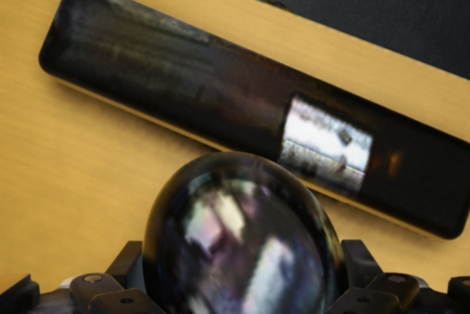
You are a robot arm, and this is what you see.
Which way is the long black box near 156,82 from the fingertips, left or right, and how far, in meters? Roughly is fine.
0.04 m left
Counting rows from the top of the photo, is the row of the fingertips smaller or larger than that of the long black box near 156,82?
Larger
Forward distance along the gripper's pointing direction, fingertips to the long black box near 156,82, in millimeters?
Around 48 mm
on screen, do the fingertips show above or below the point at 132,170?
Below
